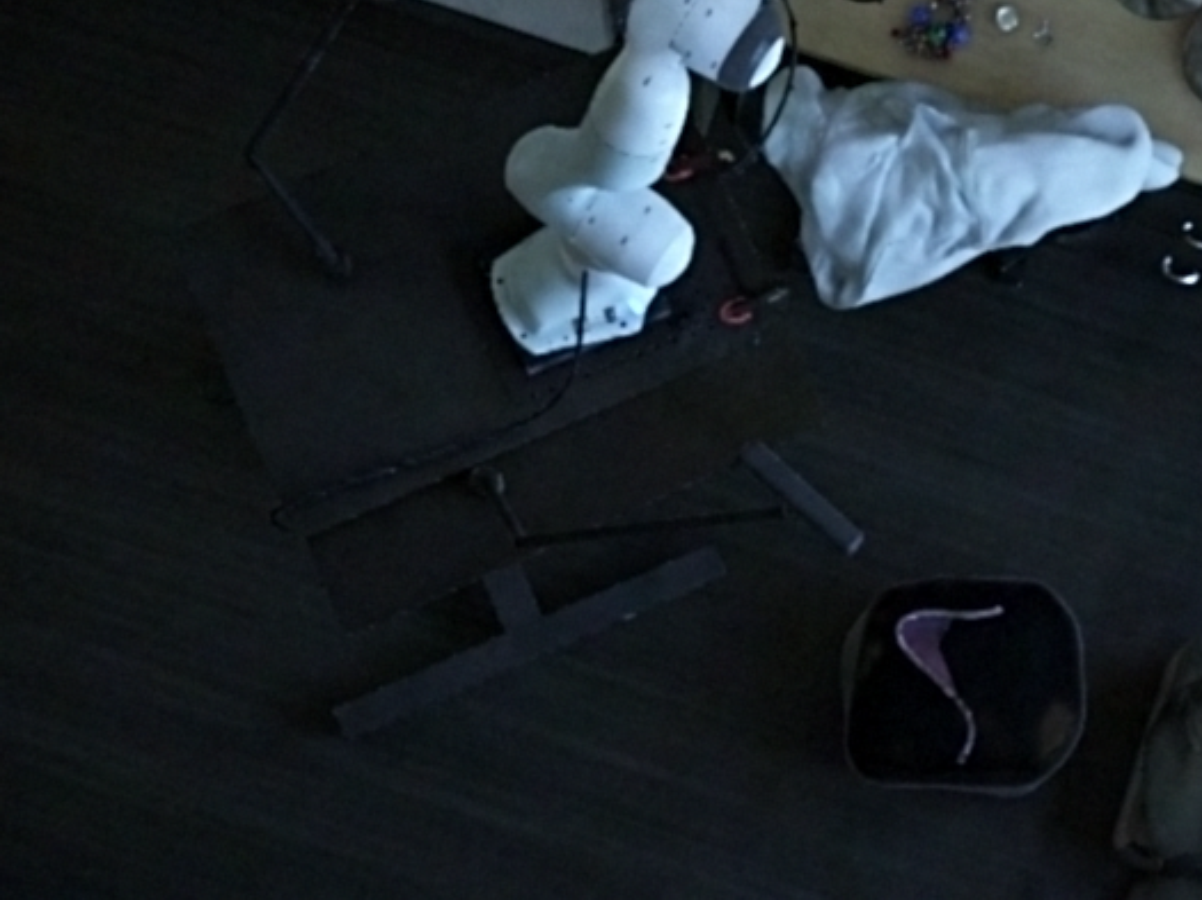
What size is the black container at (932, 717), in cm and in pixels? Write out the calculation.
Actual size ~ 37.2 cm
Edge pixels: (840, 681), (1084, 689)
Size in the image = sqrt((1084 - 840)**2 + (689 - 681)**2) = 244 px
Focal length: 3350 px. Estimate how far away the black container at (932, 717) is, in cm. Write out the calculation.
Distance = focal length * actual size / size in the image = 3350 * 37.2 / 244 = 510.7 cm
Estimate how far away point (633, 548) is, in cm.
516.7
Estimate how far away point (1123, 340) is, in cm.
523.5
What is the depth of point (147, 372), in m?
5.220
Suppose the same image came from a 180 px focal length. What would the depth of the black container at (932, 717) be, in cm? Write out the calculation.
Distance = focal length * actual size / size in the image = 180 * 37.2 / 244 = 27.4 cm
